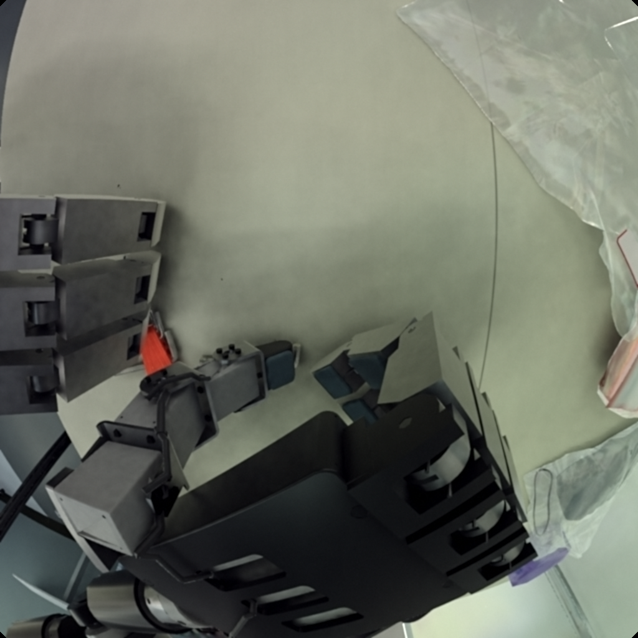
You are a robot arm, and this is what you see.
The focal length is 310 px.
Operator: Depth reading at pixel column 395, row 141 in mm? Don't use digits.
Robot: one hundred sixty-three millimetres
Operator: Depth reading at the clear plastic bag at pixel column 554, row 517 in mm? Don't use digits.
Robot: two hundred fifty-eight millimetres
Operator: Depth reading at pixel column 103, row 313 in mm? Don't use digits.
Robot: one hundred twenty-one millimetres
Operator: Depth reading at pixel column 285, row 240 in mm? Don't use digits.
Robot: one hundred eighty-two millimetres
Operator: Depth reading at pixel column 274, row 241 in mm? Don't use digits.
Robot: one hundred eighty-two millimetres
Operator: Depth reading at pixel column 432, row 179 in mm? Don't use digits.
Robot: one hundred seventy-two millimetres
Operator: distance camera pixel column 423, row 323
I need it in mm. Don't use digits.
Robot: one hundred twenty-three millimetres
